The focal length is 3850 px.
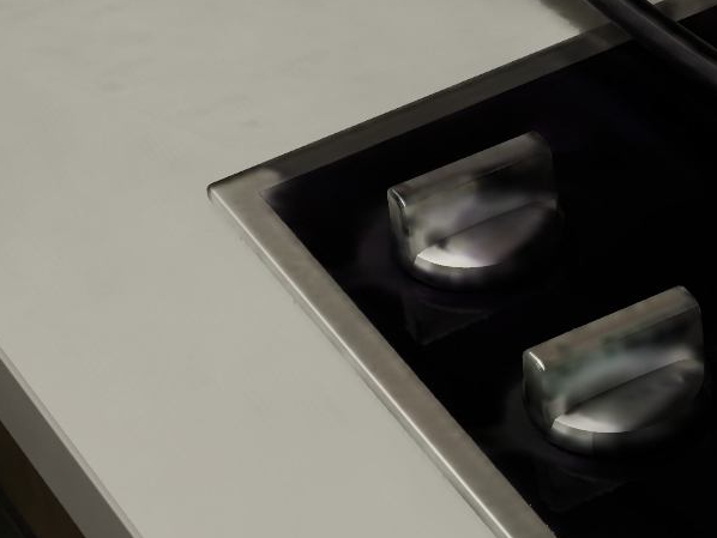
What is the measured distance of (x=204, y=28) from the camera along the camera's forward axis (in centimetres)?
104.0

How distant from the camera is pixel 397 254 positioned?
3.070ft

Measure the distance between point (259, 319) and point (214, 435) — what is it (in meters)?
0.043

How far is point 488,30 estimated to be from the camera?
3.357 ft

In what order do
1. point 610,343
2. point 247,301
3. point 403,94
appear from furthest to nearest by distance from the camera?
point 403,94 → point 247,301 → point 610,343

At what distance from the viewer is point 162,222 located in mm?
973

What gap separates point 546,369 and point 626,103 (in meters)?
0.133

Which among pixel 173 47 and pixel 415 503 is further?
pixel 173 47

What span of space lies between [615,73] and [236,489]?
17.3 cm

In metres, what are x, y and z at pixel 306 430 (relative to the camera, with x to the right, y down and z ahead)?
(-0.012, 0.038, 0.903)

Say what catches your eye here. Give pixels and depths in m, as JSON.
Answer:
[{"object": "hob knob", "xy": [645, 366], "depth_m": 0.881}]

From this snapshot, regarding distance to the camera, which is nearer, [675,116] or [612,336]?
[612,336]

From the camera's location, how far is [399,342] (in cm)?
91.6

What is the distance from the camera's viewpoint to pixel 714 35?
3.282ft

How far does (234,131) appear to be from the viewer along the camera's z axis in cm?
100.1

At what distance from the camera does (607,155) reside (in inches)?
37.99

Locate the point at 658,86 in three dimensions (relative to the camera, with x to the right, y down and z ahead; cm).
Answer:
(7.7, -4.7, 98.5)

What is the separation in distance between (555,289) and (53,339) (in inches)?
4.87
